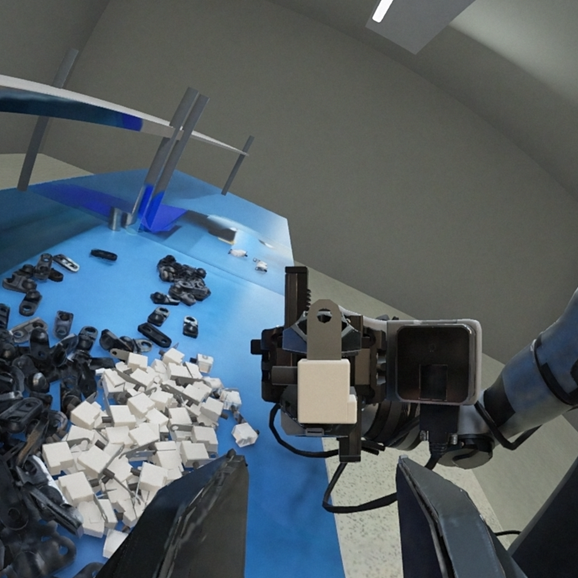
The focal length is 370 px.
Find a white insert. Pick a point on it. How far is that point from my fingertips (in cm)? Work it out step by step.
Where the fingertips would meet: at (318, 464), depth ≈ 7.7 cm
White insert: at (320, 368), depth ≈ 9.8 cm
Forward = object depth - fingertip depth = 9.8 - 7.7 = 2.1 cm
Right of the fingertips ≈ 0.0 cm
Down from the fingertips ≈ -1.9 cm
Total distance = √(forward² + right² + down²) = √(2.1² + 0.0² + (-1.9)²) = 2.8 cm
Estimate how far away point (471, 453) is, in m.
0.302
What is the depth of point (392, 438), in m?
0.305
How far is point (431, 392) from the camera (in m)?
0.198
